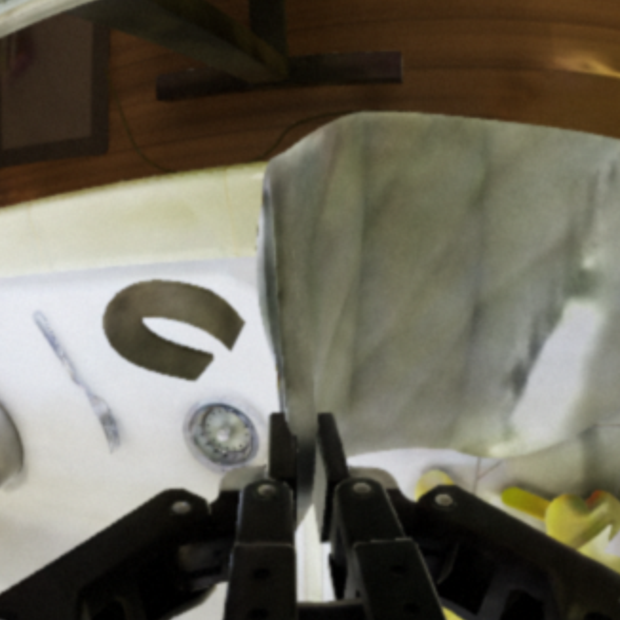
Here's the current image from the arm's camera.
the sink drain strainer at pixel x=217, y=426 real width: 7.6 centimetres
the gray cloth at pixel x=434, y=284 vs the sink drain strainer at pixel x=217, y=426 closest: the gray cloth
